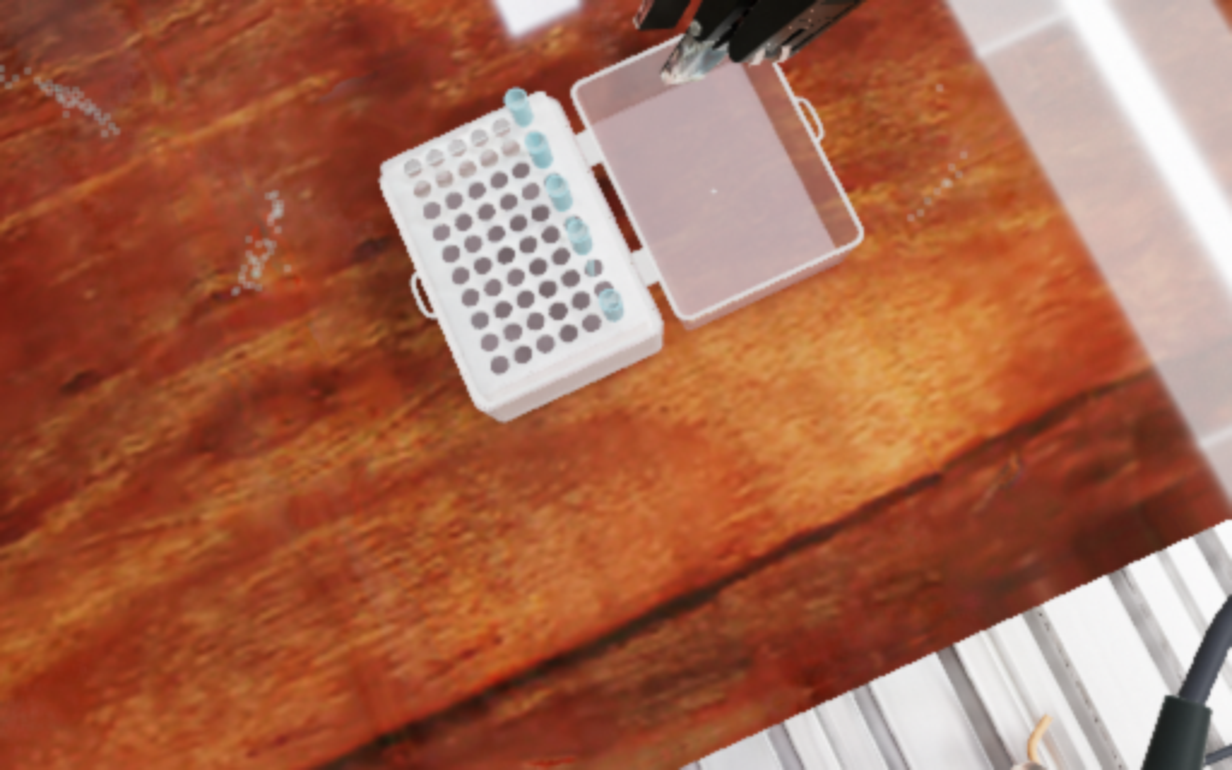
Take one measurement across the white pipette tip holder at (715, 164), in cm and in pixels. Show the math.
Real span ≈ 19.1 cm
Opposite edges: (418, 303), (819, 120)
Apparent span = √((819 - 418)² + (303 - 120)²) = 441 px
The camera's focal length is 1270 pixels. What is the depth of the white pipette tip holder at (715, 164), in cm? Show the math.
Depth = focal length · real span / apparent span = 1270 · 19.1 / 441 = 55.0 cm
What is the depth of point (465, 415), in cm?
58.2
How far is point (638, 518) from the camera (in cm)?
56.6
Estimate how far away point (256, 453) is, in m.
0.586
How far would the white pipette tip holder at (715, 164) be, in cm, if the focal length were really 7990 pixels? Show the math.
Depth = focal length · real span / apparent span = 7990 · 19.1 / 441 = 346.1 cm
